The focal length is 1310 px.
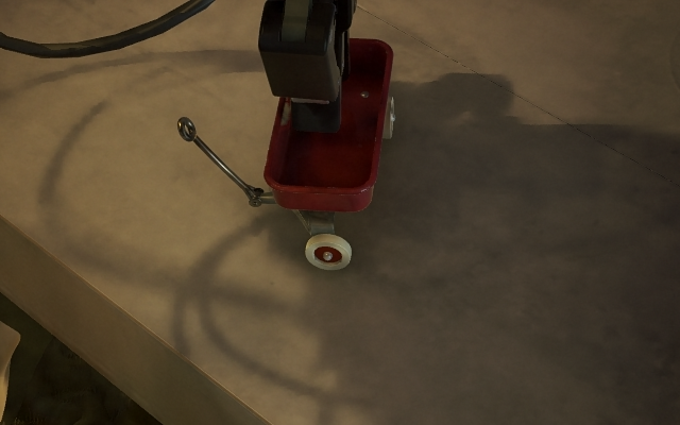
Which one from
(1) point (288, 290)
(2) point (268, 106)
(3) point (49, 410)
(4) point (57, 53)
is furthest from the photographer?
(3) point (49, 410)

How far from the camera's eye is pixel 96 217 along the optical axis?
614mm

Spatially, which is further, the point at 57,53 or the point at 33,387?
the point at 33,387

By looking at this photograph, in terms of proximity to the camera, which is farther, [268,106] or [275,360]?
[268,106]

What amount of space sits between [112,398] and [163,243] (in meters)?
0.493

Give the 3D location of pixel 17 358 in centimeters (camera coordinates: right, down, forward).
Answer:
(-29.1, 13.2, 118.3)

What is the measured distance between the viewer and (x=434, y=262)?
59.3 centimetres

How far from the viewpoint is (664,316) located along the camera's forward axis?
0.572 meters

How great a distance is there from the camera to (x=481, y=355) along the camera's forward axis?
22.04 inches

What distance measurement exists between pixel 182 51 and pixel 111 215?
4.56 inches

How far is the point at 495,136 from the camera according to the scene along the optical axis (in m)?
0.645

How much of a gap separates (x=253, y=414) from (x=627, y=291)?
174mm

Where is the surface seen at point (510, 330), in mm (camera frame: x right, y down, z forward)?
(74, 51, 568)

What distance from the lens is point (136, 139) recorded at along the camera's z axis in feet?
2.120

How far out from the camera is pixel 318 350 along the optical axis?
563 millimetres

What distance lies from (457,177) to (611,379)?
0.129m

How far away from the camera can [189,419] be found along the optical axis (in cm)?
60.4
